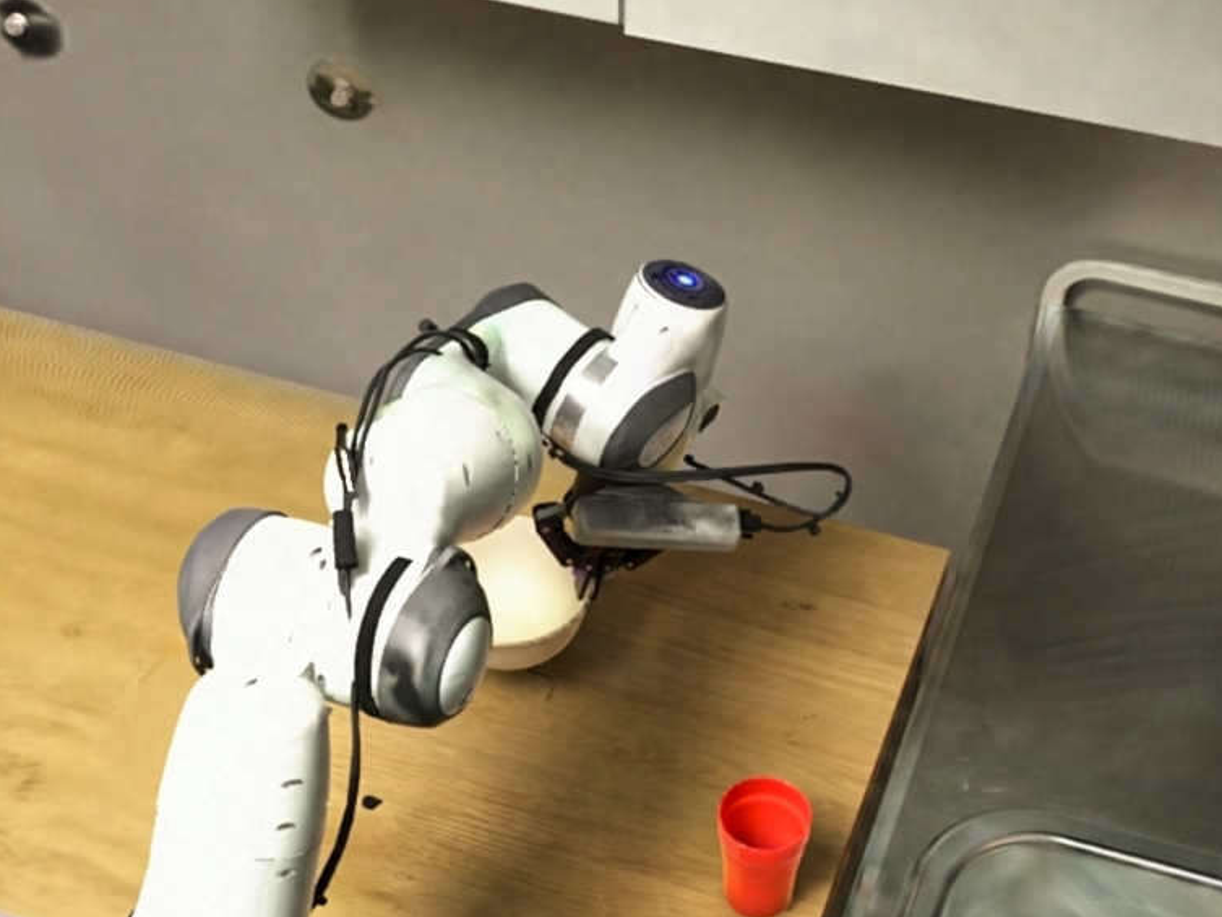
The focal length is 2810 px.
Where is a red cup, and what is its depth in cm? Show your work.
Position in the image: (765, 873)
Edge pixels: (722, 848), (802, 848)
Size in the image = 802 − 722 = 80 px
Real size ≈ 6.4 cm
Distance = focal length × real size ÷ size in the image = 2810 × 6.4 ÷ 80 = 224.8 cm
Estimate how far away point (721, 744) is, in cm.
240.5
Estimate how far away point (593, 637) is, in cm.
248.9
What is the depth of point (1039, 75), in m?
2.238
